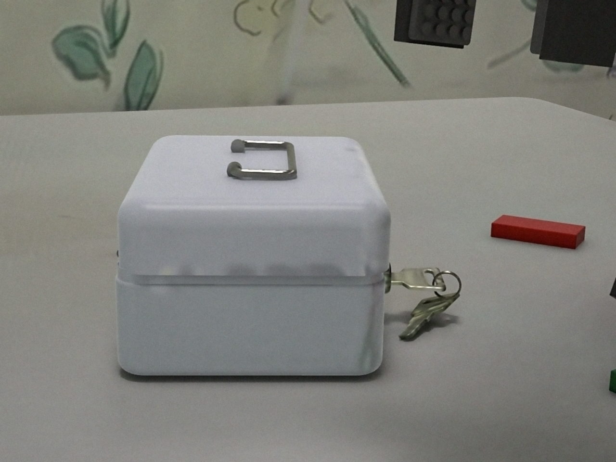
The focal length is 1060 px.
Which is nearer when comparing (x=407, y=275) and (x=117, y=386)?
(x=117, y=386)

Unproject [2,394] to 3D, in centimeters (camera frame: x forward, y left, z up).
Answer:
(34.3, 9.9, -5.3)

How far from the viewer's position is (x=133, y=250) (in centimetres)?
34.1

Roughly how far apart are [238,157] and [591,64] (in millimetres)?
196

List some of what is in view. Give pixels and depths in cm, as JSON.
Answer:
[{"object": "white lock box", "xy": [204, 226], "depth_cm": 33.8}, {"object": "red domino", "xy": [558, 236], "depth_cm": 51.2}, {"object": "silver cash box key", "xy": [419, 277], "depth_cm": 41.0}]

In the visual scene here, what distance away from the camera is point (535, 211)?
57.9 cm

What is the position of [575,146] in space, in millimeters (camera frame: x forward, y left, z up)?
(756, -191, 60)

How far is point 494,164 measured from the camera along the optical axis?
694mm

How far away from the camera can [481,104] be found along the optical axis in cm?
93.1

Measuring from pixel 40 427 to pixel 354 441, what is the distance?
0.312ft

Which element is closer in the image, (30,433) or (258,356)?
(30,433)

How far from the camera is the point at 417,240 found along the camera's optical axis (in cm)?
52.1

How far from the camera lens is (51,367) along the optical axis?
0.364 meters

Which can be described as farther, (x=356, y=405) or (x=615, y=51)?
(x=356, y=405)

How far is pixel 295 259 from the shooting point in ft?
1.124

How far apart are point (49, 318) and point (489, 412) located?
0.575ft

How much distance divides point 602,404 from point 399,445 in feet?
0.246

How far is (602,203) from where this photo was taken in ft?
1.960
